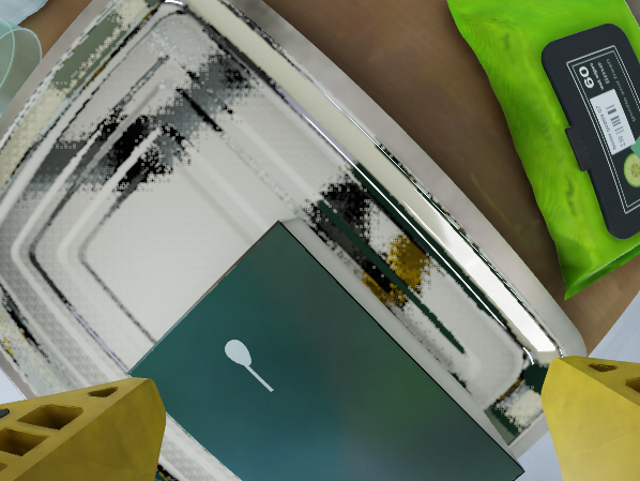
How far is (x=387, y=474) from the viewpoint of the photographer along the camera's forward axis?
5.77 inches

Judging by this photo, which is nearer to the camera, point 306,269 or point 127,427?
point 127,427

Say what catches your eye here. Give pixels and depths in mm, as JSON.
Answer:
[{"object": "dark teal box", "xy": [326, 350], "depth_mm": 143}, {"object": "bright green wipes packet", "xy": [580, 129], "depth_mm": 169}]

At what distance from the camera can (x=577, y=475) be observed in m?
0.07

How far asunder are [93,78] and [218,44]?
79mm

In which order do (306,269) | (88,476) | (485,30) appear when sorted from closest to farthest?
(88,476), (306,269), (485,30)

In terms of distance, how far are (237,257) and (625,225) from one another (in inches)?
7.89

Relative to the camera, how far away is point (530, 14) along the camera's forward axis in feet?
0.57

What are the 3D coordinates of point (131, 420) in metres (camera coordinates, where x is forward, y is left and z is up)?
(0.079, 0.040, -0.038)

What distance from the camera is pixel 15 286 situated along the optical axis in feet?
0.75

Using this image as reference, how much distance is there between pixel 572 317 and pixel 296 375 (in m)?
0.17

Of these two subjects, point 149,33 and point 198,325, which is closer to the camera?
point 198,325

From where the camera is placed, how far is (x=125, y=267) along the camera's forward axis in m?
0.22

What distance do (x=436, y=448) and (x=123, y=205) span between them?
0.20 m

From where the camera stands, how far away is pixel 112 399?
7.5 centimetres

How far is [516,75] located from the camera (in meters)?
0.18

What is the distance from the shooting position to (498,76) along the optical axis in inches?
7.53

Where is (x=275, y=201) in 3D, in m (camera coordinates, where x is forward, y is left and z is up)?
(0.217, 0.023, 0.020)
